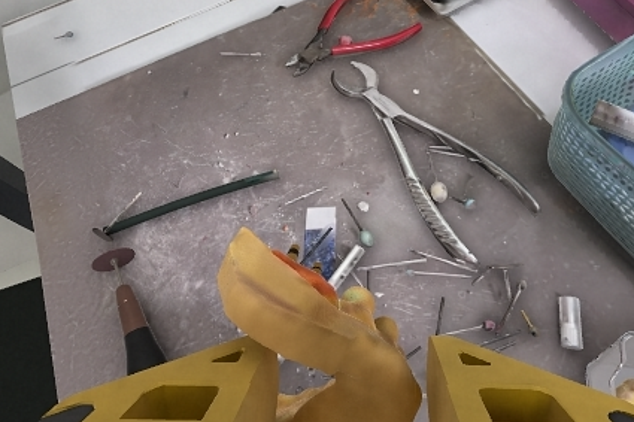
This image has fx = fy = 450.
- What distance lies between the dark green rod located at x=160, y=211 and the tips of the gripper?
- Distance is 28.1 centimetres.
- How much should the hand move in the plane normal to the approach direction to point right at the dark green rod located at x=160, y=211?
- You'd move 14.8 centimetres left and 9.1 centimetres down.
